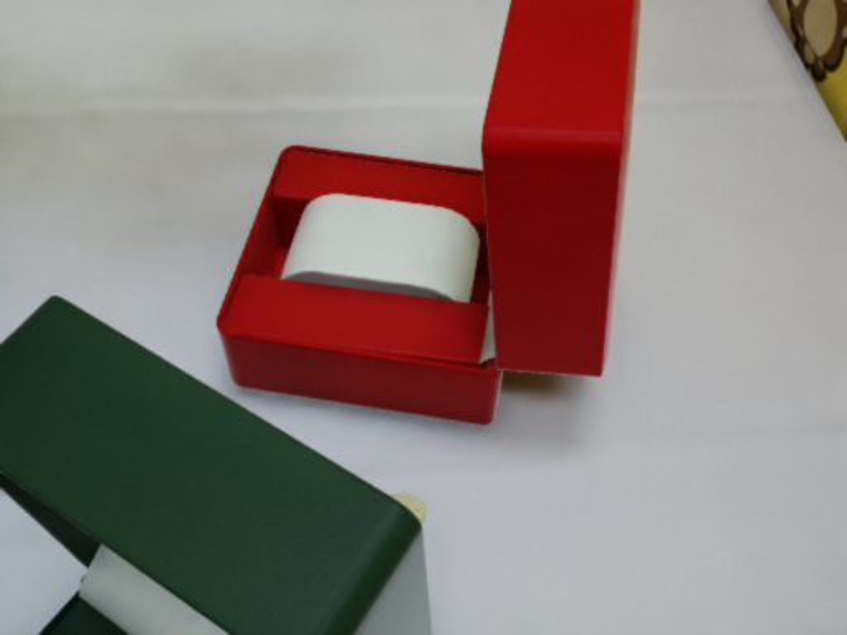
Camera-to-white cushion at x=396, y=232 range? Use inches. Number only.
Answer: 14
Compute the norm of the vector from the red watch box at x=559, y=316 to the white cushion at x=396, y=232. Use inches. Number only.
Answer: 4
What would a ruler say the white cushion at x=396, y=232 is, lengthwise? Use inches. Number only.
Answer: 3
